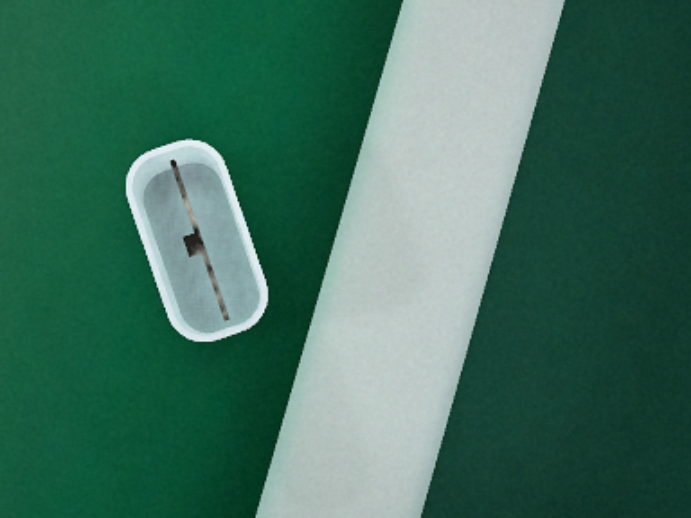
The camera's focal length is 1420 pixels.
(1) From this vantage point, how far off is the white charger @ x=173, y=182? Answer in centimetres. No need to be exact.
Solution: Around 37 centimeters.
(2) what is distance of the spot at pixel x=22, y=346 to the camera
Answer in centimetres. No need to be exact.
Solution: It's roughly 37 centimeters from the lens.
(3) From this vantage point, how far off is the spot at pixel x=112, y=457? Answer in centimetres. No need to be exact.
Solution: 37 centimeters.
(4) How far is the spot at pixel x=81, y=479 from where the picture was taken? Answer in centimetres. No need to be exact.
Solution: I'd say 37 centimeters.
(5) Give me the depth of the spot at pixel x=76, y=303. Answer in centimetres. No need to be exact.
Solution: Around 37 centimeters.
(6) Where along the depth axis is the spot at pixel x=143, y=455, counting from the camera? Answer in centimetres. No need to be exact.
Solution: Close to 37 centimeters.
